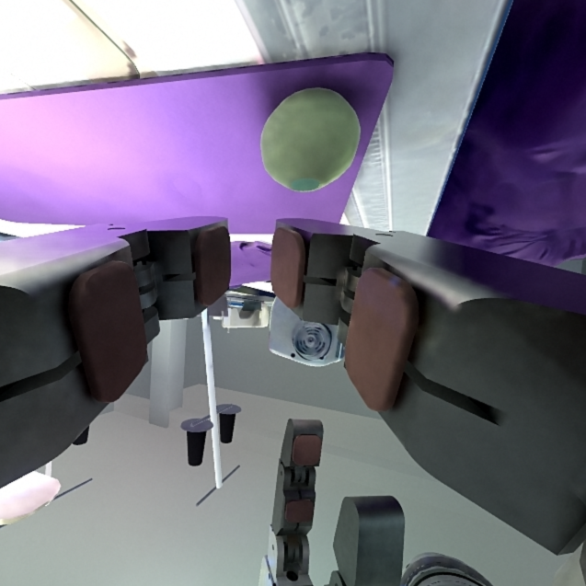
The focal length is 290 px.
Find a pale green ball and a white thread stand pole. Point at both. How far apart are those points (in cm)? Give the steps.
Pale green ball: pixel (298, 132), depth ≈ 10.7 cm
White thread stand pole: pixel (206, 332), depth ≈ 79.3 cm
Difference across the image ≈ 17.2 cm
Depth difference = 79.3 − 10.7 = 68.6 cm
Straight-line distance = √(difference across the image² + depth difference²) = √(17.2² + 68.6²) = 70.7 cm
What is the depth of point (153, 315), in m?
0.10
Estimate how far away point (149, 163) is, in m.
0.17
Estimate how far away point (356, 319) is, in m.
0.07
